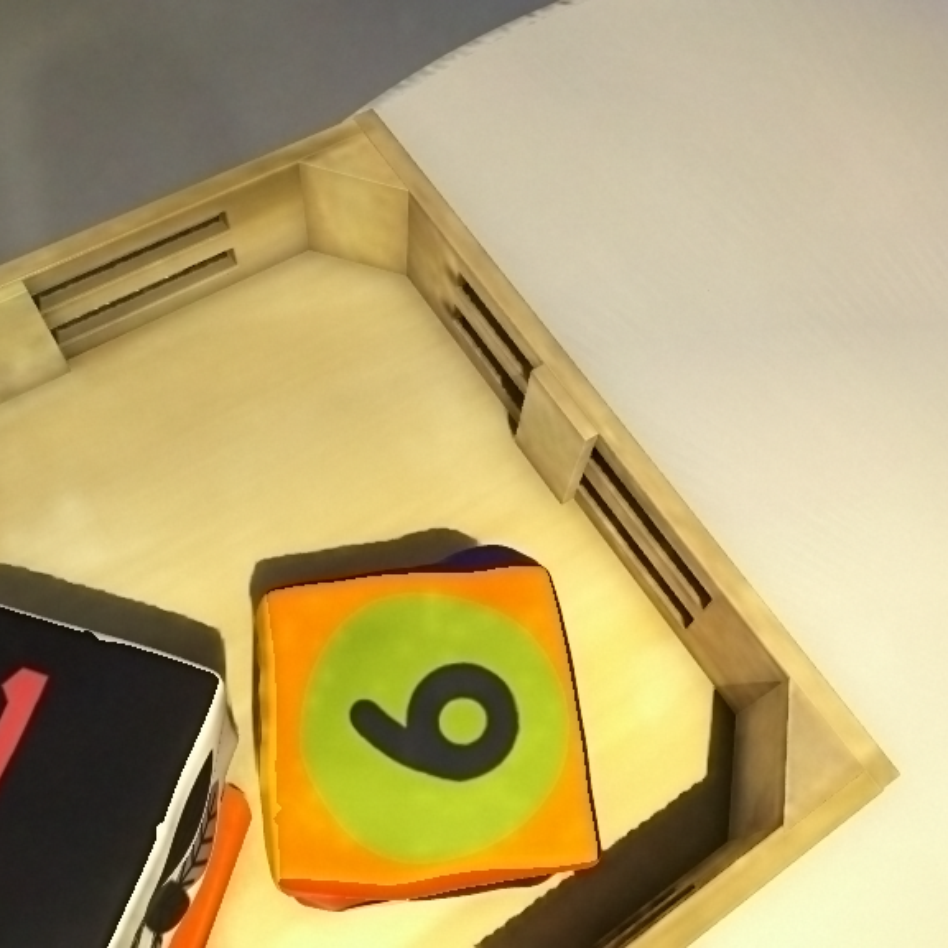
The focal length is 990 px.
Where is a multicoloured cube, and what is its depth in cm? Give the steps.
Position in the image: (413, 690)
Endpoints: (394, 568), (440, 898)
Size in the image = sqrt((440 - 394)^2 + (898 - 568)^2) = 333 px
True size ≈ 7.7 cm
Depth = focal length * true size / size in the image = 990 * 7.7 / 333 = 22.9 cm
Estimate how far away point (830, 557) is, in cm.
35.4
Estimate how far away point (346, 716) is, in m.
0.236
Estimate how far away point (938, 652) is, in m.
0.341
